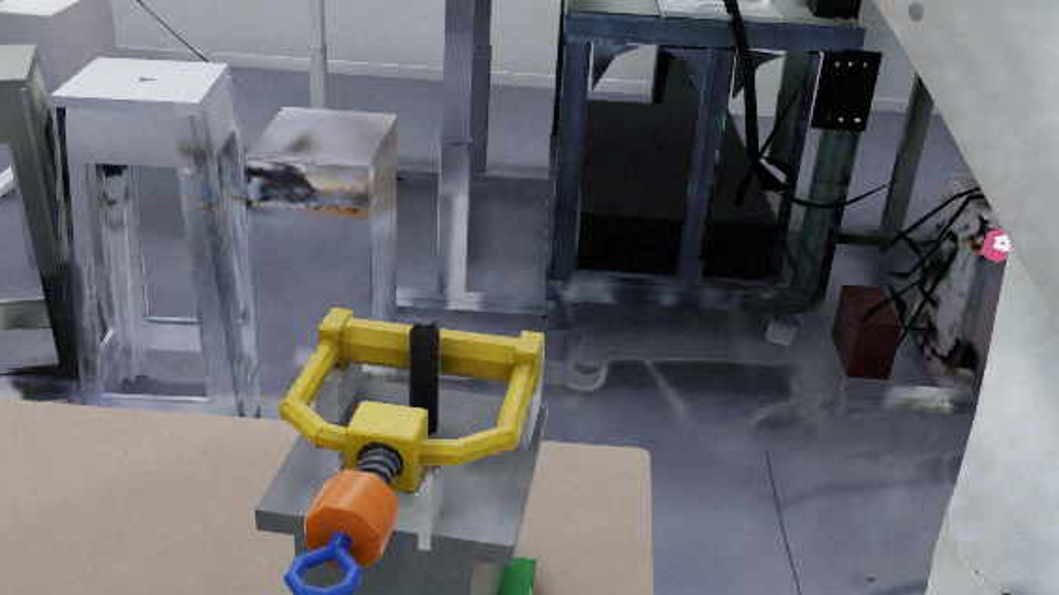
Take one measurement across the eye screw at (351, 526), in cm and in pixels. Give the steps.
True span ≈ 2.8 cm
Edge pixels: (311, 507), (386, 544)
Span in pixels = √((386 - 311)² + (544 - 507)²) = 84 px
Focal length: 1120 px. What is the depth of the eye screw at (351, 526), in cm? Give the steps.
Distance from the camera = focal length × true span / span in pixels = 1120 × 2.8 / 84 = 37.3 cm
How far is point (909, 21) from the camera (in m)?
0.342
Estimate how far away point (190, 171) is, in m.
1.846
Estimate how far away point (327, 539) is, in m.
0.369
